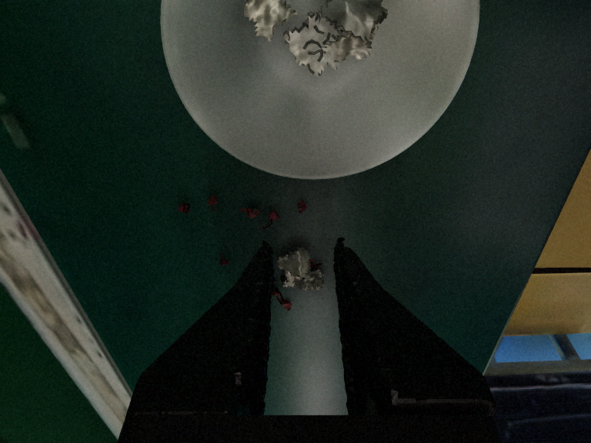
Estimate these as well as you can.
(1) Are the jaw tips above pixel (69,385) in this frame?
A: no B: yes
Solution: B
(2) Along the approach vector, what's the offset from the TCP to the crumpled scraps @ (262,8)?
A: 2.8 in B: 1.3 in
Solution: B
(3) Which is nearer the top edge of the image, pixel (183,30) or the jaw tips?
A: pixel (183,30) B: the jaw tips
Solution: A
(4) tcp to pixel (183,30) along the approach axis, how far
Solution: 0.6 in.
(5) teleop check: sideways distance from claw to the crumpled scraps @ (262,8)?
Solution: Left: 0.5 in.
